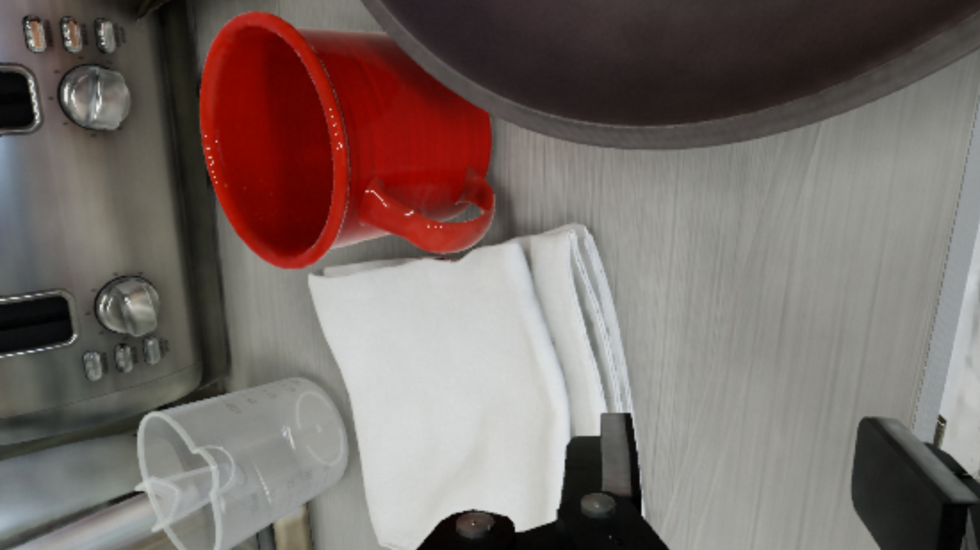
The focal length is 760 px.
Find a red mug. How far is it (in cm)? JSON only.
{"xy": [305, 130], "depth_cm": 33.3}
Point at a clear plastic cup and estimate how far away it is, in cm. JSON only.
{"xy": [218, 499], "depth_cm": 36.7}
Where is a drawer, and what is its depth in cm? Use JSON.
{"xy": [963, 403], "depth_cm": 52.6}
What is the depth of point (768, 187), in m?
0.246
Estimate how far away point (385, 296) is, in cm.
34.9
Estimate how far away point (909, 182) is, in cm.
21.9
